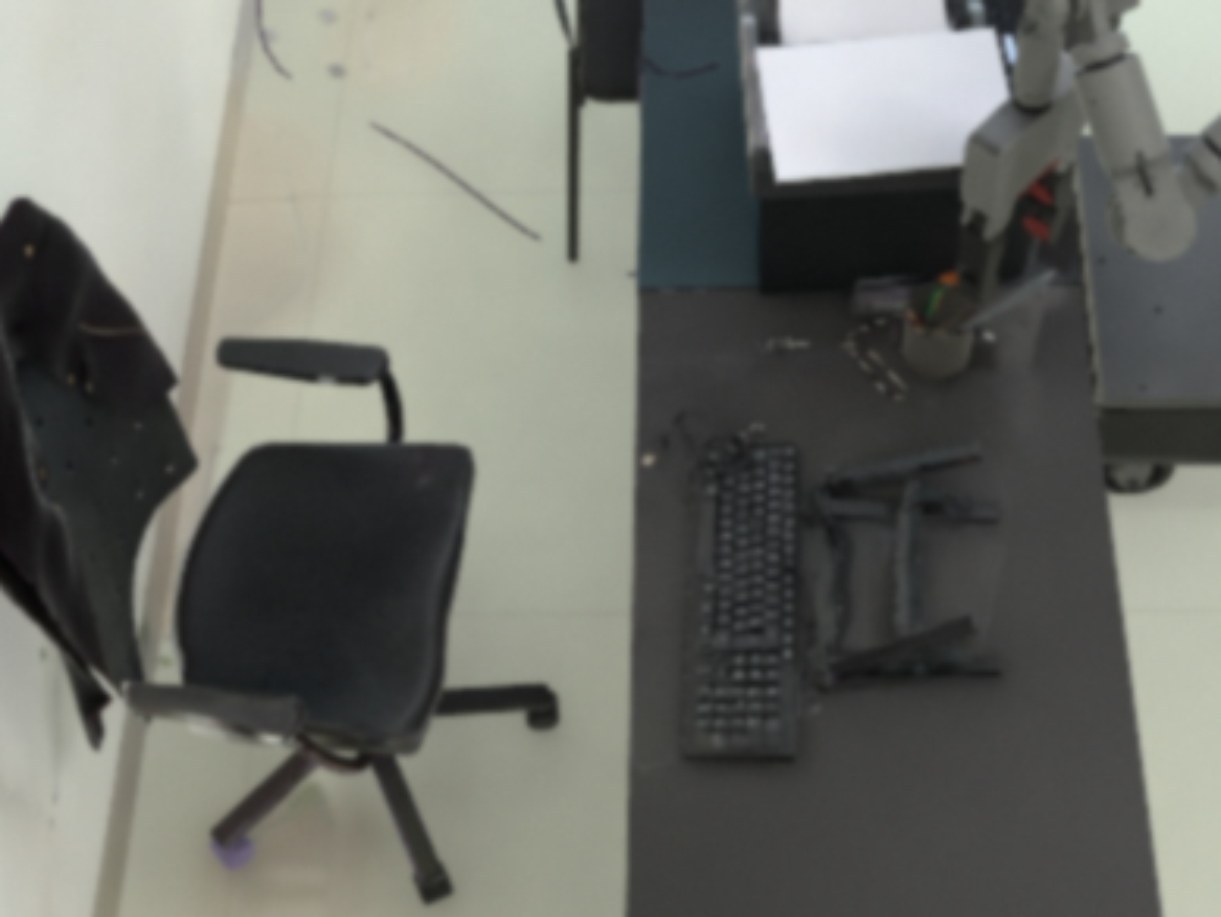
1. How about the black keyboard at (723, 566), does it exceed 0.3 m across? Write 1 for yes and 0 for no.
0
